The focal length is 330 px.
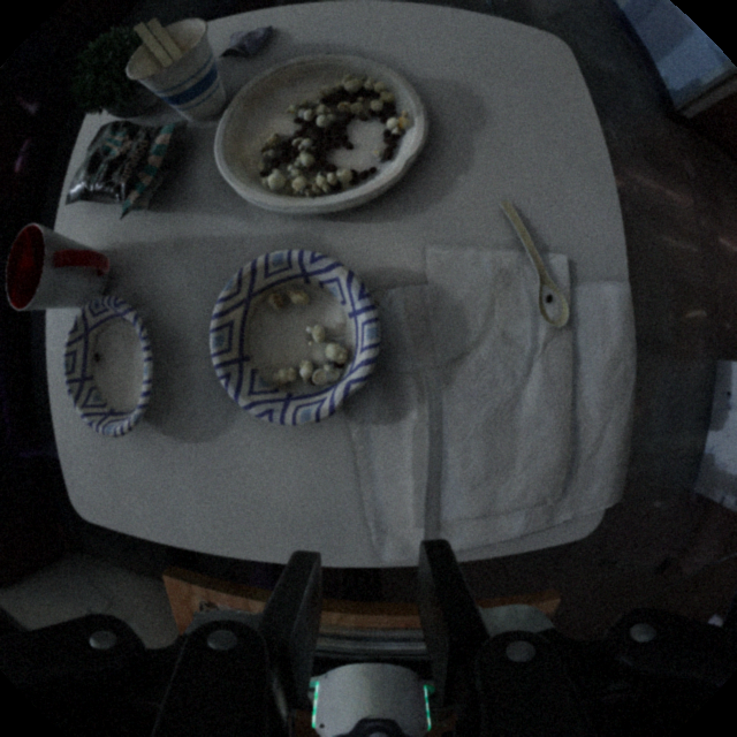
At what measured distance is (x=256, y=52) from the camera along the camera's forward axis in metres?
0.261

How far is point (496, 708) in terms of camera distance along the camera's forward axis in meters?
0.020

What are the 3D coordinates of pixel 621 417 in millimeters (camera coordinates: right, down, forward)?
(306, 59, 312)

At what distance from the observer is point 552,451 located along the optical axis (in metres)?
0.312

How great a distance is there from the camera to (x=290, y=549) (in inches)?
12.74

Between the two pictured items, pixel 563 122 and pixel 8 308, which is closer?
pixel 563 122

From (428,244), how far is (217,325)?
207 millimetres

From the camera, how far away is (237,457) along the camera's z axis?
31.2 centimetres

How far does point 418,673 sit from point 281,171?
63.1cm

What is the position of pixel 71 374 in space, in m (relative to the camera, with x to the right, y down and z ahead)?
(-0.344, 0.007, 0.270)

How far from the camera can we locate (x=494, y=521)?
0.322 meters

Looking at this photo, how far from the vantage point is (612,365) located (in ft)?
1.004

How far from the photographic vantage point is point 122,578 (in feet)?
1.872

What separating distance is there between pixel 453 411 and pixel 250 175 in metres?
0.314

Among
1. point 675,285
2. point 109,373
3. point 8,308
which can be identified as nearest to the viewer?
point 109,373

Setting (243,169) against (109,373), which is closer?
(243,169)

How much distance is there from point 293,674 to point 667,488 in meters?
2.014
